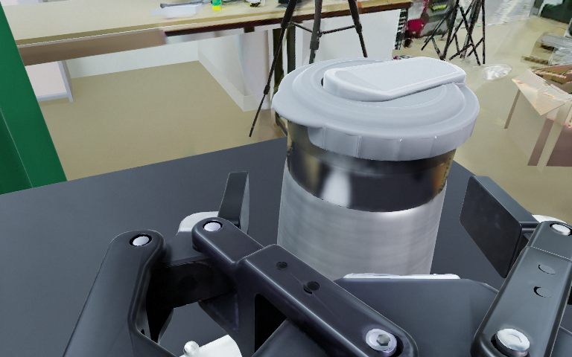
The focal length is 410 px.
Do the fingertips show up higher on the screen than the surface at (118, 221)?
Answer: Yes.
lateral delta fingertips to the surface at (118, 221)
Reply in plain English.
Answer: The lateral offset of the surface at (118, 221) from the gripper fingertips is 22.3 cm left.
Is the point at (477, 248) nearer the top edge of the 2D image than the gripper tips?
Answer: No.
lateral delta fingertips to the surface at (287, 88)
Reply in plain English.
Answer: The lateral offset of the surface at (287, 88) from the gripper fingertips is 2.6 cm left.
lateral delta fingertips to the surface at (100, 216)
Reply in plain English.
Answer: The lateral offset of the surface at (100, 216) from the gripper fingertips is 24.8 cm left.
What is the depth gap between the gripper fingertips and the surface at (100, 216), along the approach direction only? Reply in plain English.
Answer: The remaining forward travel before the fingers are even with the surface at (100, 216) is 27.5 cm.
